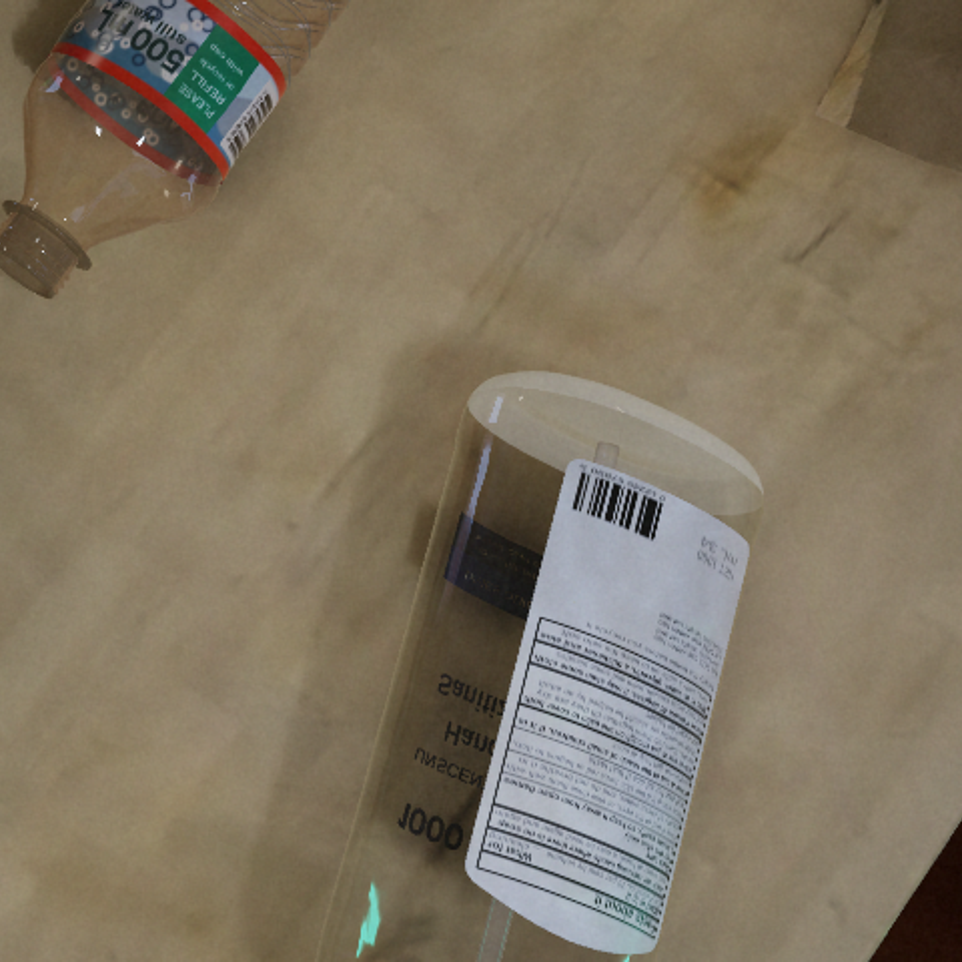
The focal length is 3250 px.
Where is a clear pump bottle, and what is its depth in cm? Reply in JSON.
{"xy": [590, 538], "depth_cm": 87.9}
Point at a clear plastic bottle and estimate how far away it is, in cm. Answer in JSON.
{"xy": [97, 165], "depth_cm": 94.4}
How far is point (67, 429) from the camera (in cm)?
97.4
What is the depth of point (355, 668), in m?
0.95
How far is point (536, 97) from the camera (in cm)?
100.4
